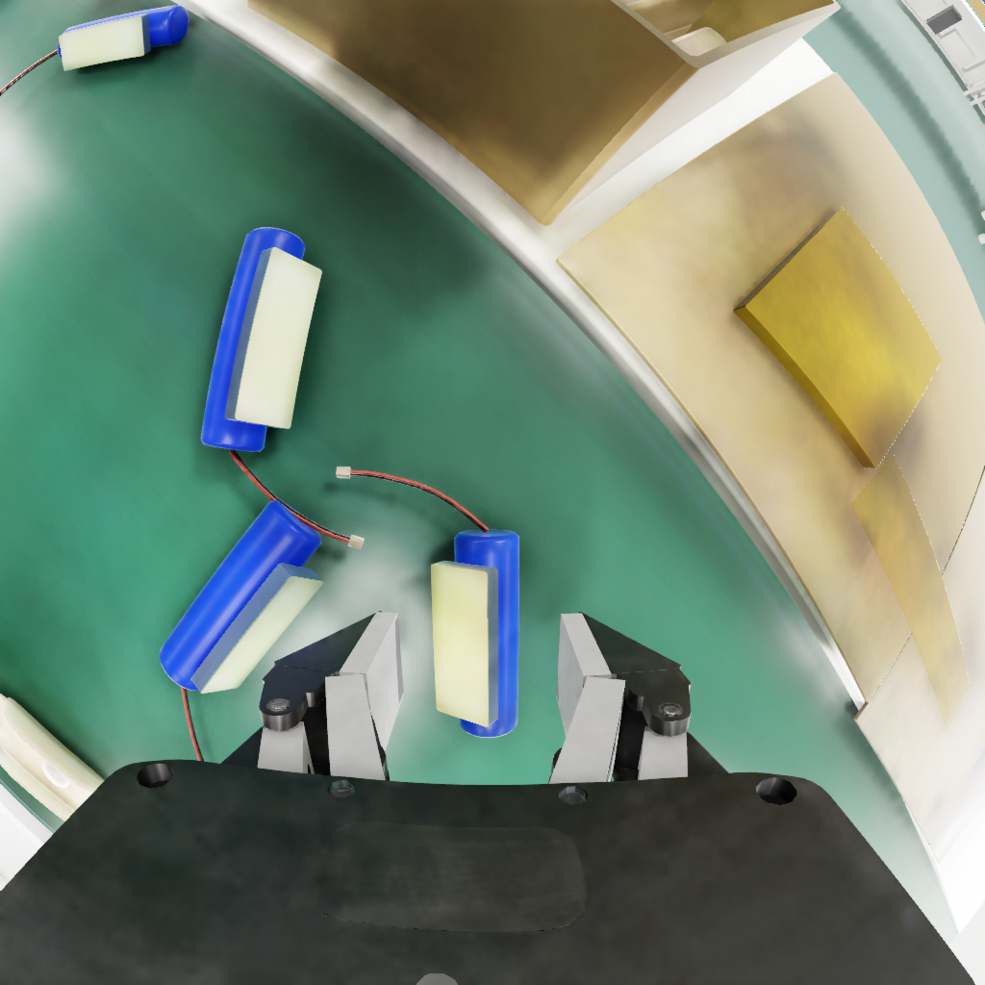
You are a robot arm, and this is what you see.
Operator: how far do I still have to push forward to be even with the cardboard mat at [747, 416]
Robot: around 3.8 centimetres
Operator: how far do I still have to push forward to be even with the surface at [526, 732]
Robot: around 2.6 centimetres
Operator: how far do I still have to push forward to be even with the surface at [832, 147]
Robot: around 6.9 centimetres
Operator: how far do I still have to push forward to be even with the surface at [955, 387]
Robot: around 8.7 centimetres
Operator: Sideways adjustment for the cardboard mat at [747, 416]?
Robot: right 9.9 centimetres
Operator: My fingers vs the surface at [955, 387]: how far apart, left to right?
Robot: right 30.5 centimetres
